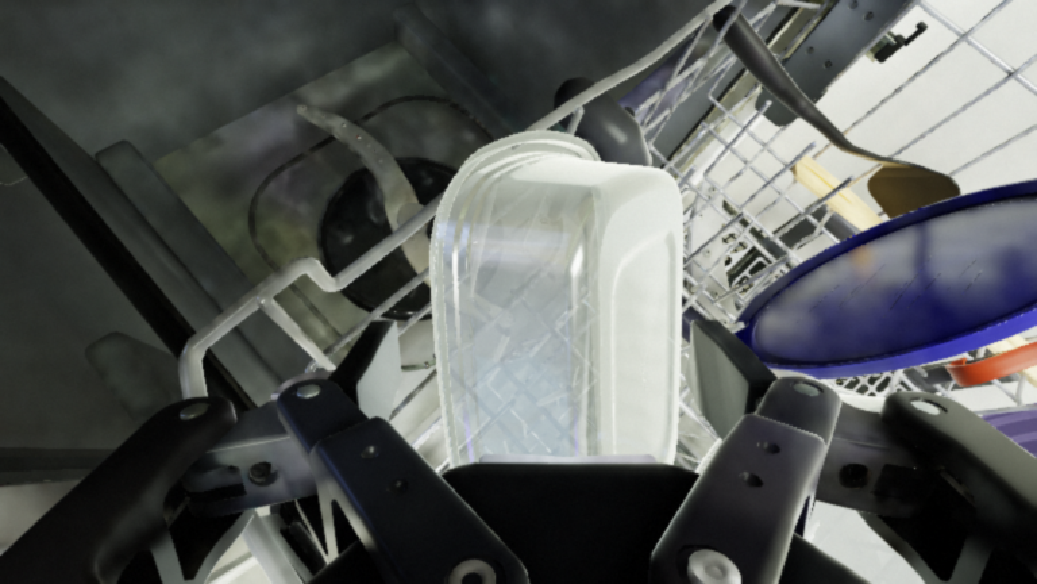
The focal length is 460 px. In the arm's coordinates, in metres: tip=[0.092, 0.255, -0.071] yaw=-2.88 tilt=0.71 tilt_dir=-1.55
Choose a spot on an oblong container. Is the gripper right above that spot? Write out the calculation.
Oblong container: pixel (593, 269)
Spot straight below the gripper: (537, 336)
Error right in the picture: about 0.014 m
Error up in the picture: about 0.018 m
Picture right, in the arm's axes = (cos(yaw), sin(yaw)) = (cos(-2.88), sin(-2.88)) = (-0.966, -0.259)
Picture up, in the arm's axes = (-sin(yaw), cos(yaw)) = (0.259, -0.966)
Move = error right * picture right + error up * picture up = 0.014 * (-0.966, -0.259) + 0.018 * (0.259, -0.966) = (-0.009, -0.021) m
Target = tip + move = (0.092, 0.255) + (-0.009, -0.021) = (0.083, 0.234) m
Distance to move = sqrt((-0.009)^2 + (-0.021)^2) = 0.023 m
Lined up (within 0.02 m)? 0.023 >= 0.02, so no
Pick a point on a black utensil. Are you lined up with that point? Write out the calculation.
Black utensil: pixel (891, 180)
Spot straight below the gripper: (537, 336)
Error right in the picture: about 0.349 m
Error up in the picture: about 0.185 m
Picture right, in the arm's axes = (cos(yaw), sin(yaw)) = (cos(-2.88), sin(-2.88)) = (-0.966, -0.259)
Picture up, in the arm's axes = (-sin(yaw), cos(yaw)) = (0.259, -0.966)
Move = error right * picture right + error up * picture up = 0.349 * (-0.966, -0.259) + 0.185 * (0.259, -0.966) = (-0.289, -0.269) m
Target = tip + move = (0.092, 0.255) + (-0.289, -0.269) = (-0.197, -0.014) m
Distance to move = sqrt((-0.289)^2 + (-0.269)^2) = 0.395 m
Lined up (within 0.02 m)? 0.395 >= 0.02, so no
